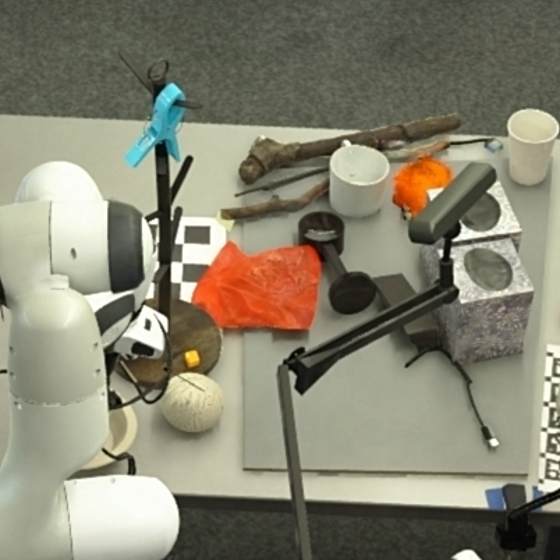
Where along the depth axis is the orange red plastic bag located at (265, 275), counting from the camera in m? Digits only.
3.85
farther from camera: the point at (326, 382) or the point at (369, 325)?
point at (326, 382)
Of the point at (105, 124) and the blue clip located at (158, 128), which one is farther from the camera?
point at (105, 124)
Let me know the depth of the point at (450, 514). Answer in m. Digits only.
3.62
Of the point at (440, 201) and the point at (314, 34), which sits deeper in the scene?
point at (314, 34)
